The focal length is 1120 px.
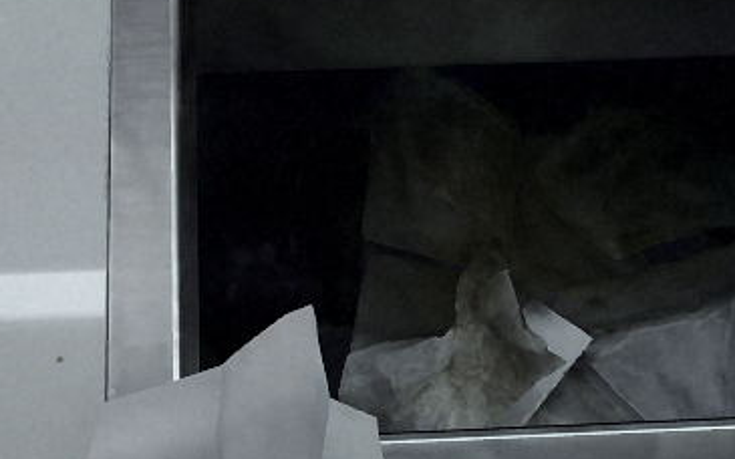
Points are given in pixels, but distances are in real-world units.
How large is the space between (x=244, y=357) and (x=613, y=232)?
14.74 inches

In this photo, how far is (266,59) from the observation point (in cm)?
38.5

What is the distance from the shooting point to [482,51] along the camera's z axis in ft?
1.288

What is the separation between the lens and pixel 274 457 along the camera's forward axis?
0.148 m

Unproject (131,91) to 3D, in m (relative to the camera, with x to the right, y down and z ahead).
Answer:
(-0.062, -0.036, 0.293)

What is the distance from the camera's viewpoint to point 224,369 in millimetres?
170

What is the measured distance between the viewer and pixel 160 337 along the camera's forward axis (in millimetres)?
265

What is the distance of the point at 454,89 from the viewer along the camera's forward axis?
526mm

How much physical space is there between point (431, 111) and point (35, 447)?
30.0 centimetres

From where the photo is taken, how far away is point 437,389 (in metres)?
0.440

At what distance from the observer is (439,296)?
20.10 inches

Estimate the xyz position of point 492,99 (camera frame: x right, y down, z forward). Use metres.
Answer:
(0.073, -0.076, 0.681)

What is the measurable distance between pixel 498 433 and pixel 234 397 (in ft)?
0.373

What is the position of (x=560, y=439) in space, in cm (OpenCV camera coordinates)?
(4.5, 4.9, 26.2)

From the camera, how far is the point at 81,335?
0.869 feet
